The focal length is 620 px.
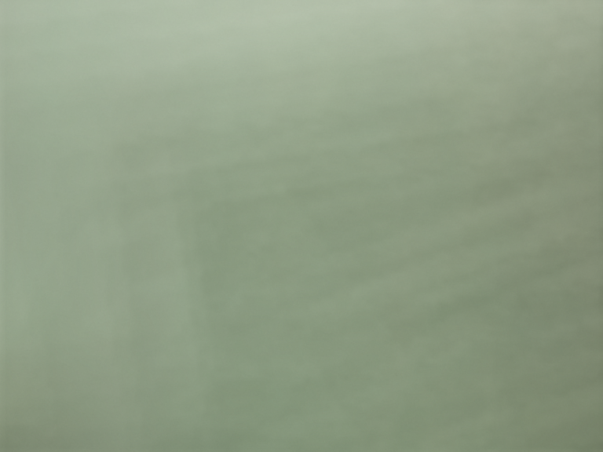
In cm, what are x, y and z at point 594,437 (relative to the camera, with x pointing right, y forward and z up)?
(4.8, 10.1, -3.5)

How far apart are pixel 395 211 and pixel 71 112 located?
0.06 m

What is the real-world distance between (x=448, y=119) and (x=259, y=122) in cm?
3.5

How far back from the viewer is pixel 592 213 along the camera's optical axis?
110 mm

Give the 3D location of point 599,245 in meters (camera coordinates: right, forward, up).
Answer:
(0.053, 0.109, -0.003)

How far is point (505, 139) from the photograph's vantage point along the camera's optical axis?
114 mm

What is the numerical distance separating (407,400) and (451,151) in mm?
45

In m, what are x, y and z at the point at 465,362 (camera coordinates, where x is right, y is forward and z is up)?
(0.028, 0.104, -0.023)

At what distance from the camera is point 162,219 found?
11.1 centimetres

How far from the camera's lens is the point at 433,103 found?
4.56 inches

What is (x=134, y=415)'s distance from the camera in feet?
0.34

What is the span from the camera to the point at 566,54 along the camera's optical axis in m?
0.12

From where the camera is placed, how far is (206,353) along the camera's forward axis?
0.10 meters

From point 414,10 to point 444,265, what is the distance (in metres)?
0.05

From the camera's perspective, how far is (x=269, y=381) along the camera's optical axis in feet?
0.34

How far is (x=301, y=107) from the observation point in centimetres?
11.6

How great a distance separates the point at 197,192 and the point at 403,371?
0.159ft
